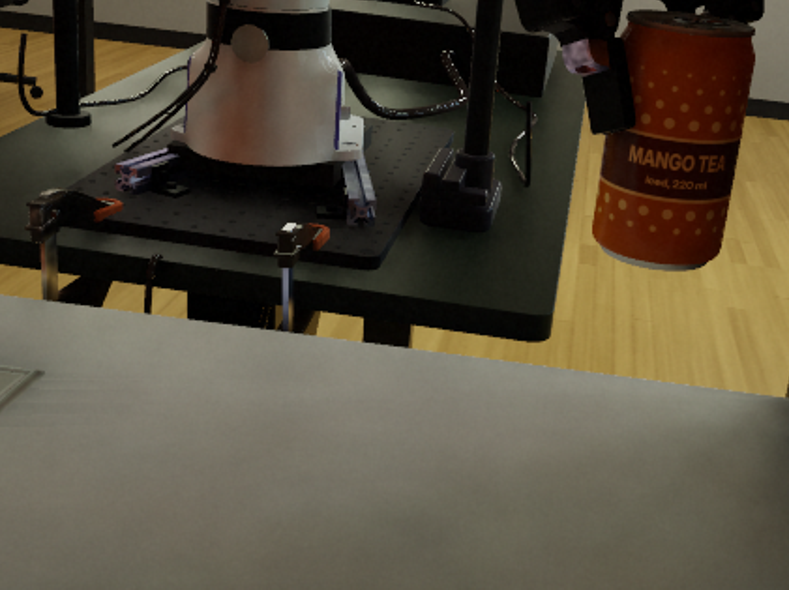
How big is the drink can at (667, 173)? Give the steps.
True size ≈ 10.7 cm
Edge pixels: (652, 269), (693, 13)
Size in pixels = sqrt((693 - 652)^2 + (269 - 13)^2) = 259 px
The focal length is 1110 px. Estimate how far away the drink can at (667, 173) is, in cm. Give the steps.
Distance from the camera = focal length * true size / size in pixels = 1110 * 10.7 / 259 = 45.9 cm
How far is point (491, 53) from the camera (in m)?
1.052
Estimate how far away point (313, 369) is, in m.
0.790
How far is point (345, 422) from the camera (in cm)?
72.3
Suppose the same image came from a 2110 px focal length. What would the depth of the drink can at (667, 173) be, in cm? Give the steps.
Distance from the camera = focal length * true size / size in pixels = 2110 * 10.7 / 259 = 87.2 cm
